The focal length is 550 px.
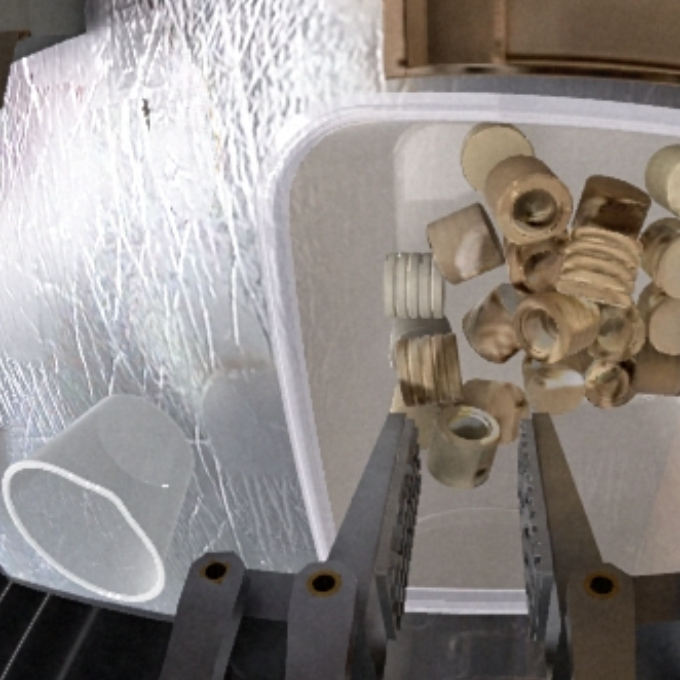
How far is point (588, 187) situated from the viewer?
0.429 feet

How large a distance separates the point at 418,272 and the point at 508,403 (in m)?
0.048

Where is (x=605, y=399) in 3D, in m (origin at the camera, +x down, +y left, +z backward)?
(0.019, -0.081, -0.156)

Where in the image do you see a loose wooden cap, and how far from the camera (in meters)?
(450, 450), 0.143 meters

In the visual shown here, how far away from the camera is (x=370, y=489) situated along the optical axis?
4.51 inches

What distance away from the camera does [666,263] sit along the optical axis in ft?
0.405

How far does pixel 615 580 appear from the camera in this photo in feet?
0.247

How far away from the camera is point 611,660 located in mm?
62

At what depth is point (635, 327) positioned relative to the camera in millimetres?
140

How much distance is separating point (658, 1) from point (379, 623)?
16.7 cm

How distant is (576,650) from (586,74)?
0.332 ft

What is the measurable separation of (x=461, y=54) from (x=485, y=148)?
0.031 metres

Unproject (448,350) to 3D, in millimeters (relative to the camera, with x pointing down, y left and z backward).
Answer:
(3, -28, -142)

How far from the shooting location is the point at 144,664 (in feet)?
2.496

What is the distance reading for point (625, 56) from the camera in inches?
4.86
